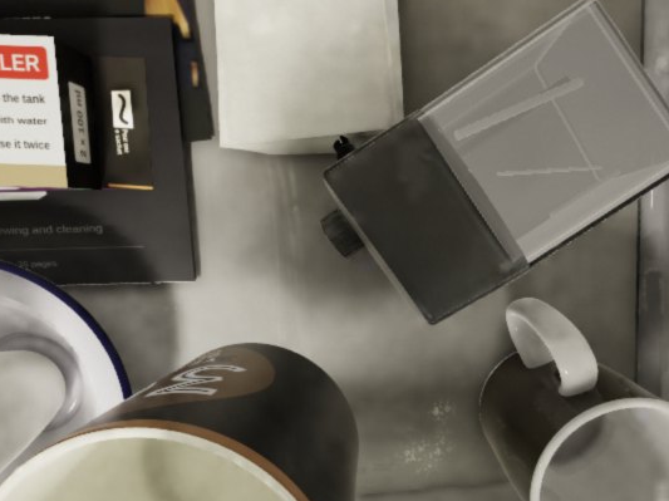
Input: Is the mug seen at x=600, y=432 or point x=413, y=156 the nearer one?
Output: point x=413, y=156
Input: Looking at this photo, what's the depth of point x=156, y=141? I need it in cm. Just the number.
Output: 28.0
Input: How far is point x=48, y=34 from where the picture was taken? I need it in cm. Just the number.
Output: 27.8
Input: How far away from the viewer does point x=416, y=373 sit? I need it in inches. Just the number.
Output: 11.5
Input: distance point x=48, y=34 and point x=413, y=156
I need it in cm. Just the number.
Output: 21.7
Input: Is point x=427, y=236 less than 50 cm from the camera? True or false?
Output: True.
